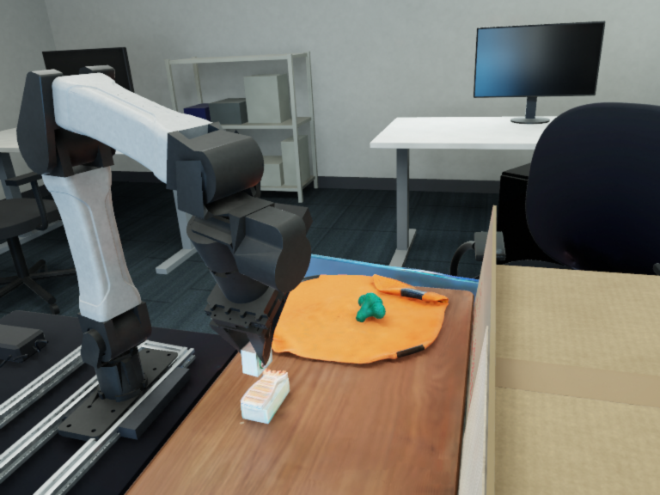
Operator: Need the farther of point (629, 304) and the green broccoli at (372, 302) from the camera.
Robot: green broccoli at (372, 302)
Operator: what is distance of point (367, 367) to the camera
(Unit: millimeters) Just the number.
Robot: 739
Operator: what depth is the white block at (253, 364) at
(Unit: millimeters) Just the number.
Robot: 623
